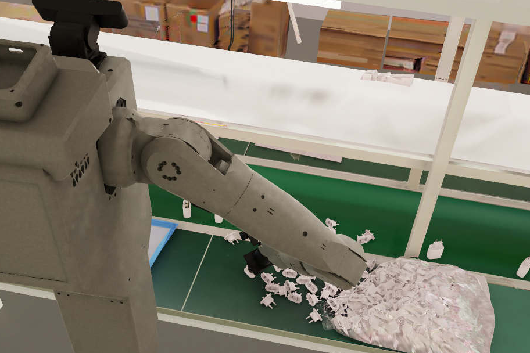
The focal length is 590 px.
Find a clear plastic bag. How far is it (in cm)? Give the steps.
Location: (440, 320)
Opposite edges: (355, 288), (494, 327)
Size in the image = sqrt((494 - 355)^2 + (327 - 288)^2) = 144 px
True size ≈ 42.3 cm
Distance = focal length * true size / size in the image = 590 * 42.3 / 144 = 173.3 cm
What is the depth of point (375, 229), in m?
2.118
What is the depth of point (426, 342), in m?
1.683
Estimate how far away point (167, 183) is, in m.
1.109
